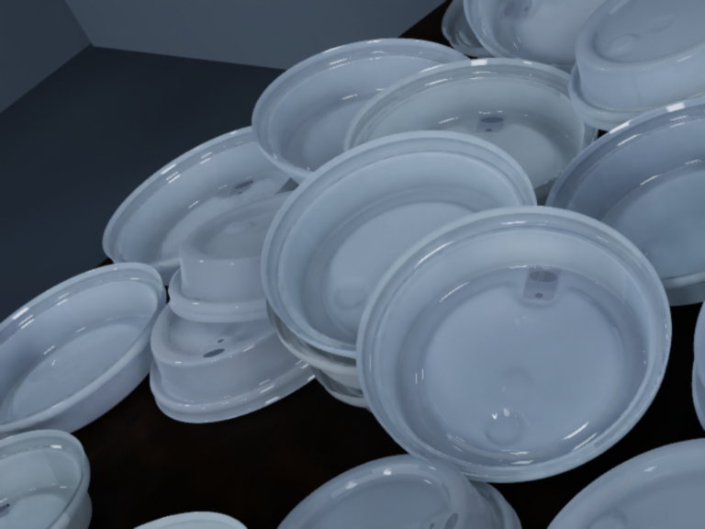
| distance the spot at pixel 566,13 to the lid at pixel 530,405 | 24cm |
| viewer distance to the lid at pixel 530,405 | 56cm |
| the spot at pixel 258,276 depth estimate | 67cm |
